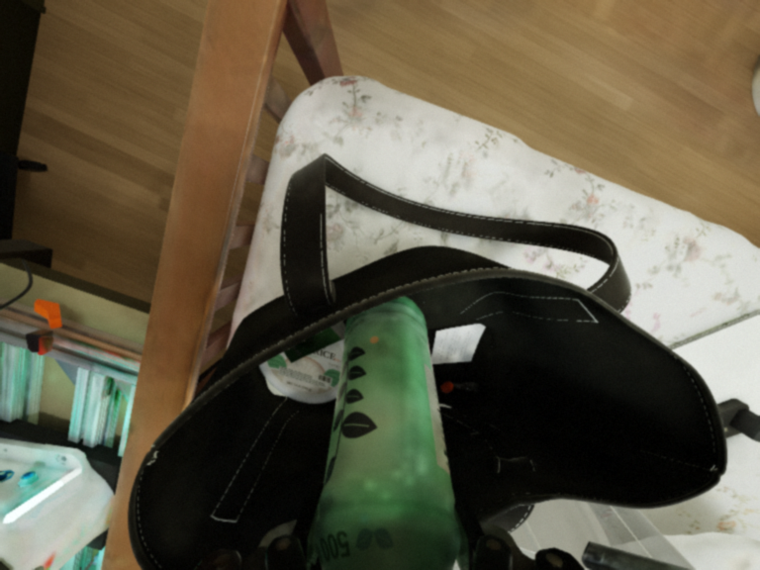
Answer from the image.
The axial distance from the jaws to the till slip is 28 cm.
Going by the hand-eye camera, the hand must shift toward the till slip up.
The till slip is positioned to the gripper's right.
